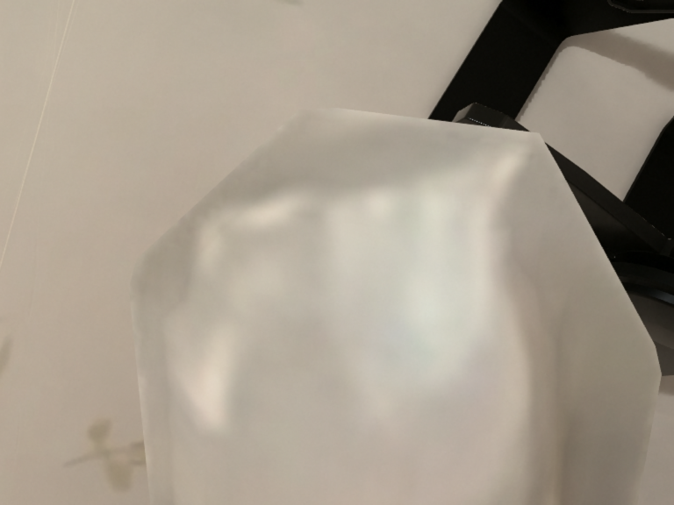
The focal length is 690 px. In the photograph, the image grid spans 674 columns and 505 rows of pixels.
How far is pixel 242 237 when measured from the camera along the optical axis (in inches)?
3.26

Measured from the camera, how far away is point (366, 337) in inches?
2.93

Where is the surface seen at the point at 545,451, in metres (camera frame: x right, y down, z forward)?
(0.026, 0.025, 0.084)

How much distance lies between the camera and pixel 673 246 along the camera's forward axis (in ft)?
0.884

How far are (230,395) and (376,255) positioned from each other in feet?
0.076

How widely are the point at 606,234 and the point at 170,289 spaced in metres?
0.248

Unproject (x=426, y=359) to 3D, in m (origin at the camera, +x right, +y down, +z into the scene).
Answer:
(0.010, 0.012, 0.075)

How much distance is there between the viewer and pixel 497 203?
83 millimetres

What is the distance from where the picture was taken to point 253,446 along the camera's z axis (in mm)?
80

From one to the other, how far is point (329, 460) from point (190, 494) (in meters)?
0.024

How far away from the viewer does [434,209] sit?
81 mm

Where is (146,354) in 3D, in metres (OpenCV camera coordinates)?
(-0.026, 0.014, 0.093)

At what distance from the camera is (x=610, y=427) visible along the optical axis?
0.309 feet

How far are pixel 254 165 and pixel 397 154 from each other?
1.7cm

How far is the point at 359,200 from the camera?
0.267ft

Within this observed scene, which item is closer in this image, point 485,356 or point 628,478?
point 485,356

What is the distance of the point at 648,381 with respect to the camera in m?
0.092

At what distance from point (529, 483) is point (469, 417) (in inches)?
0.54

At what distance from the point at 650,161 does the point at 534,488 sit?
48.9 cm
